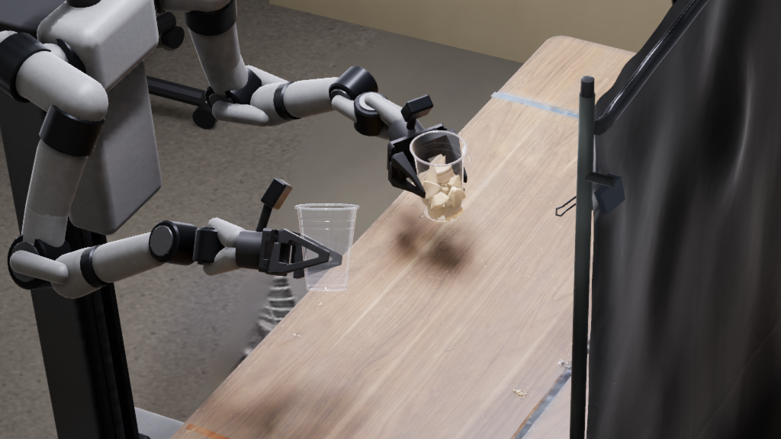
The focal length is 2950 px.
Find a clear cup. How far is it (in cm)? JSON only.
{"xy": [339, 234], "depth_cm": 433.7}
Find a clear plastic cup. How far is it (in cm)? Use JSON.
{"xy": [441, 184], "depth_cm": 463.8}
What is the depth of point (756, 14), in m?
3.990
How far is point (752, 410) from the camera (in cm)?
440.8
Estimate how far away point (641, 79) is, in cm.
353.5
